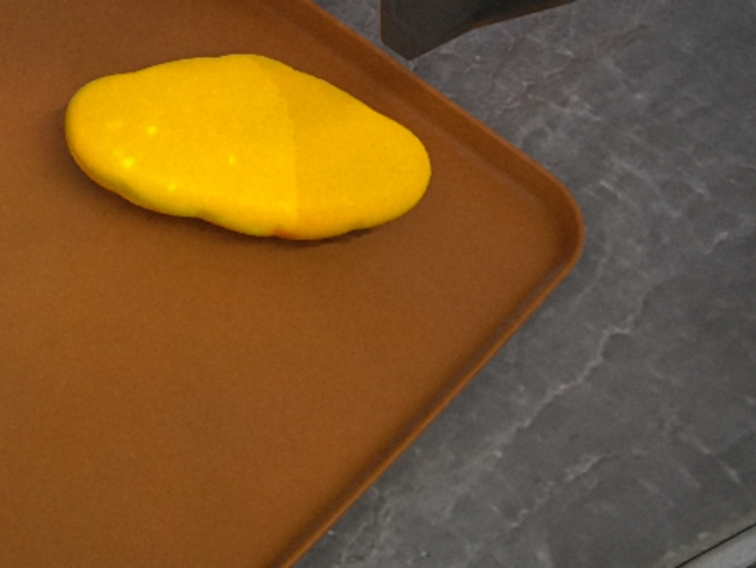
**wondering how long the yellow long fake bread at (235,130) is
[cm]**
I make the yellow long fake bread at (235,130) about 12.4 cm.

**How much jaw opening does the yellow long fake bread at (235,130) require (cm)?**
Maybe 6.0 cm.

